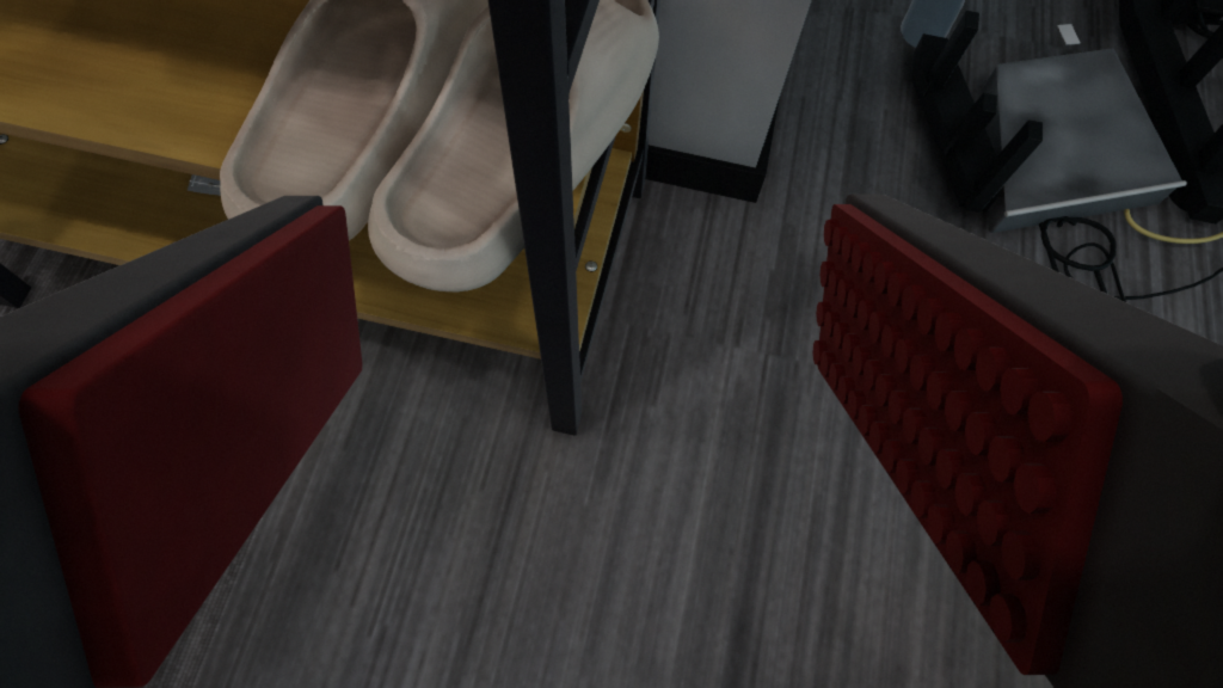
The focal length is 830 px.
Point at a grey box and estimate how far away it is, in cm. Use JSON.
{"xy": [1009, 171], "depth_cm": 86.0}
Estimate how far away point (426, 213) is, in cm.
51.1
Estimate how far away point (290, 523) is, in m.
0.756
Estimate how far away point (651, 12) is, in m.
0.578
